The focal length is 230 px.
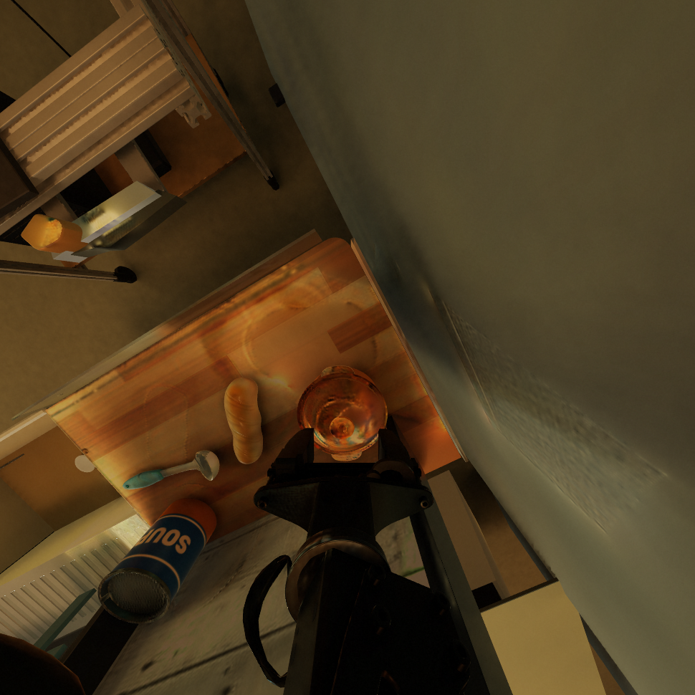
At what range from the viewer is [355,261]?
22.9cm

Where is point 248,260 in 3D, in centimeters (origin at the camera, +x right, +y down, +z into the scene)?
(-32.3, -28.9, 74.3)

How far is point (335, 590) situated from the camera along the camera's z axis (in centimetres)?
7.2

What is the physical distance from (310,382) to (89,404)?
0.256m

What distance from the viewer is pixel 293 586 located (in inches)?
3.39

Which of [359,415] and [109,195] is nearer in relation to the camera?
[359,415]

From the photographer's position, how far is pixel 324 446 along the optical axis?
0.227 meters

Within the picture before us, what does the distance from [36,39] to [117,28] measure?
41.56 inches

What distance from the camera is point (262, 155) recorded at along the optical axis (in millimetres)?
676

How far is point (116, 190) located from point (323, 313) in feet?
2.294

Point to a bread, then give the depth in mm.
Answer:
[241, 417], 240 mm

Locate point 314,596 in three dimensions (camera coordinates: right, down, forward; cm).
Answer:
(-1.1, 8.1, 7.7)

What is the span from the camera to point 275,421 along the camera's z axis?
0.884 feet

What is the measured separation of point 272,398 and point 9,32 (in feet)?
4.227

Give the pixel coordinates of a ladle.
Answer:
(201,461)

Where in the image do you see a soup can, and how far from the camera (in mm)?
(146, 585), 226 mm

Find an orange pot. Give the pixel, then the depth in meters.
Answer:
(333,369), 0.216 meters

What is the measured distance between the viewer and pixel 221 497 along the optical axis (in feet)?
0.965

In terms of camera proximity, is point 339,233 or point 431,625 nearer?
point 431,625

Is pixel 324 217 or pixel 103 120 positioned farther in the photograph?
pixel 324 217

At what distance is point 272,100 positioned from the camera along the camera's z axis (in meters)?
0.645
